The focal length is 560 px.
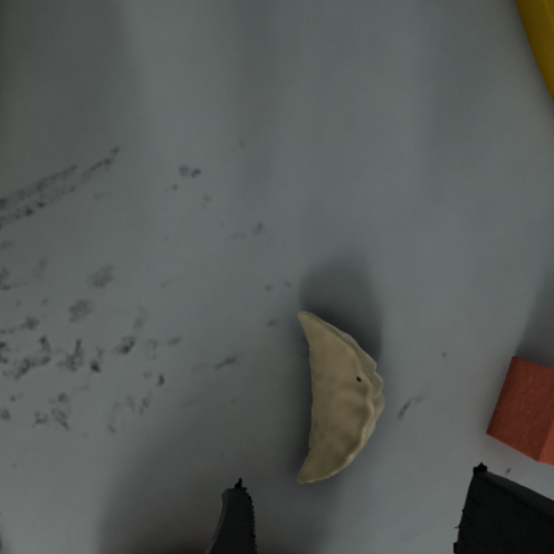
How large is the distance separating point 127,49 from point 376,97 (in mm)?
86

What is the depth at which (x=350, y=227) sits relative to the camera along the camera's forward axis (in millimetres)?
191

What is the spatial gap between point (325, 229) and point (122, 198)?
0.221 feet

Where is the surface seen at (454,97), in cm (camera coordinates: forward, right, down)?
(20.2, 6.9, -6.9)

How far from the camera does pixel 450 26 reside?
200 millimetres

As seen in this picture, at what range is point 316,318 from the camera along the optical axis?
0.17 meters

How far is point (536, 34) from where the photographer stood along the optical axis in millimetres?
208

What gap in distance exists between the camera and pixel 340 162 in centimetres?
18.8

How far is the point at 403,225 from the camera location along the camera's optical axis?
0.20 metres

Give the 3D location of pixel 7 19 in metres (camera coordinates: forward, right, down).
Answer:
(0.148, -0.079, -0.083)

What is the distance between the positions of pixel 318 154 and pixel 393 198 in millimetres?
32

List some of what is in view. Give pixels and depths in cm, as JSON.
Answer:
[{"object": "beige dumpling", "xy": [360, 393], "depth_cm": 16.8}]

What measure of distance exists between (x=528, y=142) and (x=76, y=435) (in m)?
0.21

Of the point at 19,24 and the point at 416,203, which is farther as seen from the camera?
the point at 416,203

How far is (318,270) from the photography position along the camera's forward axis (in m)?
0.19

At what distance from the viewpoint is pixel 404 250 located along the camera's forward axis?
0.20m
